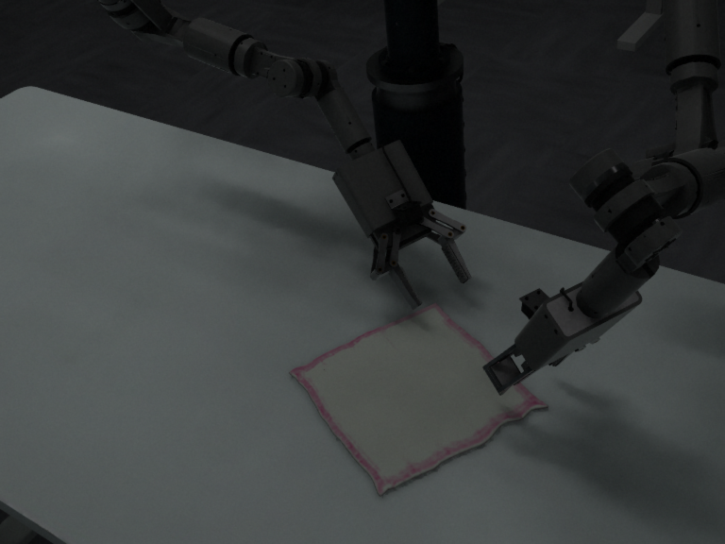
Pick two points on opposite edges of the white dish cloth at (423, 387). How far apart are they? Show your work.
Real size ≈ 22.0 cm
Edges: (334, 434), (490, 354)
Size in the image = √((490 - 334)² + (434 - 354)²) = 175 px
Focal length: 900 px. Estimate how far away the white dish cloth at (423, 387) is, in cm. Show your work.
Distance from the camera = focal length × real size / size in the image = 900 × 22.0 / 175 = 113.1 cm
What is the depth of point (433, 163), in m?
1.530
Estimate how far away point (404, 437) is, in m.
1.017
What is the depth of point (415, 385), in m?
1.078
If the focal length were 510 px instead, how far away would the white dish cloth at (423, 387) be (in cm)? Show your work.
Distance from the camera = focal length × real size / size in the image = 510 × 22.0 / 175 = 64.1 cm
